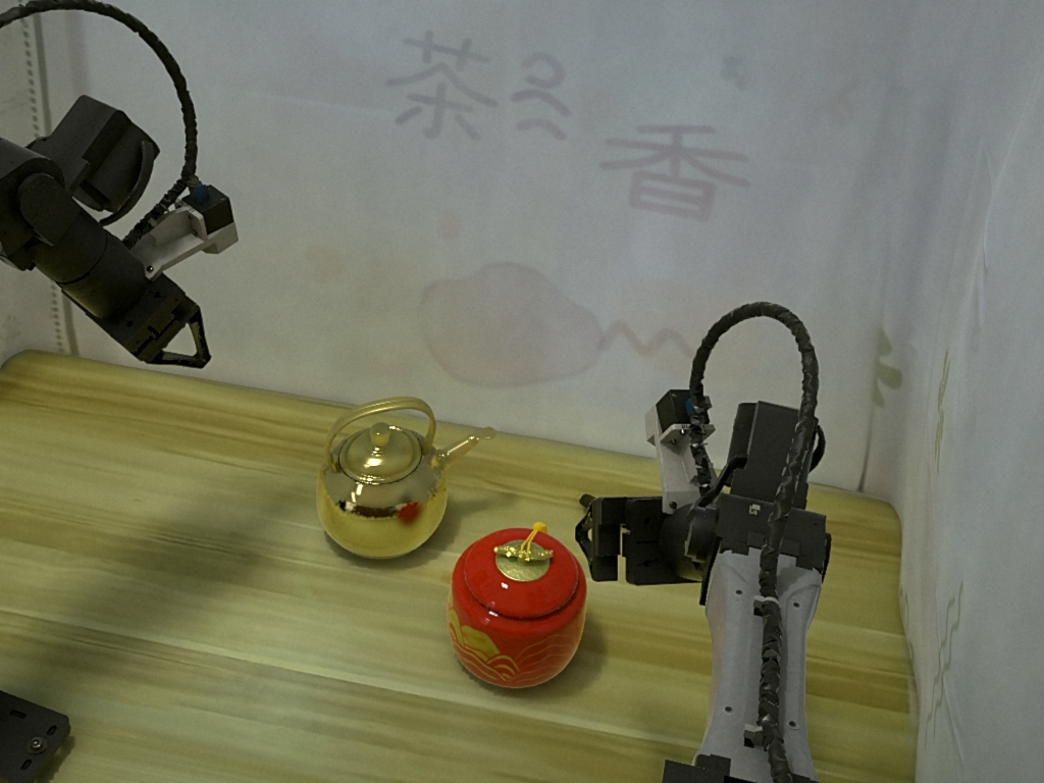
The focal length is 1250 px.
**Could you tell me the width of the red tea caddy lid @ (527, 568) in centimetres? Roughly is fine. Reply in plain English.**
Looks like 10 cm.

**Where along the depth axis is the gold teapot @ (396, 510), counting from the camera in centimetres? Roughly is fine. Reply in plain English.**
The depth is 120 cm.

